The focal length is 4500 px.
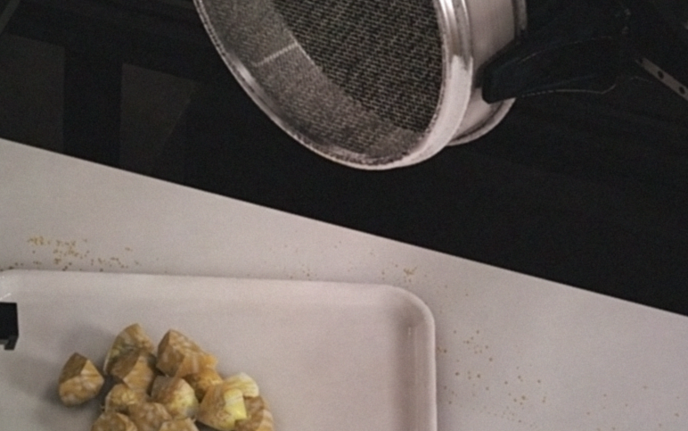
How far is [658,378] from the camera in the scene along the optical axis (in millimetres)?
2493

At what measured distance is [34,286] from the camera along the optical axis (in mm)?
2508

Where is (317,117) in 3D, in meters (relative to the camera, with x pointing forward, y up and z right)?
(2.269, 0.049, -0.013)

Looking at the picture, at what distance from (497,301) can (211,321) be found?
16.3 centimetres

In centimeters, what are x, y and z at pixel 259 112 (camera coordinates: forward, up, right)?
(297.2, 6.8, -5.6)

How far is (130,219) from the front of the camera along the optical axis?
2565 millimetres

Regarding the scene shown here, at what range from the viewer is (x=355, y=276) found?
8.336 ft

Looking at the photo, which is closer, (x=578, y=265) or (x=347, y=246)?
(x=347, y=246)

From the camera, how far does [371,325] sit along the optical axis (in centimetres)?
250.7

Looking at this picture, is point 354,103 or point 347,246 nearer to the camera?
point 354,103

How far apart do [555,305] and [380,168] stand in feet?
1.042

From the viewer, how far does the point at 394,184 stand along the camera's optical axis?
9.691 ft

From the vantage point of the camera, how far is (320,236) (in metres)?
2.564

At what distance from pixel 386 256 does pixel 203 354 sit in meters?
0.157

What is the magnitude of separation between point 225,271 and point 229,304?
0.105 ft

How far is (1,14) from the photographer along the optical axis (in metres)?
2.657

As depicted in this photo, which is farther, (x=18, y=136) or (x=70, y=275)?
(x=18, y=136)

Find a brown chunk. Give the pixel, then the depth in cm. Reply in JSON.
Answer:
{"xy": [177, 361], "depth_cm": 243.9}
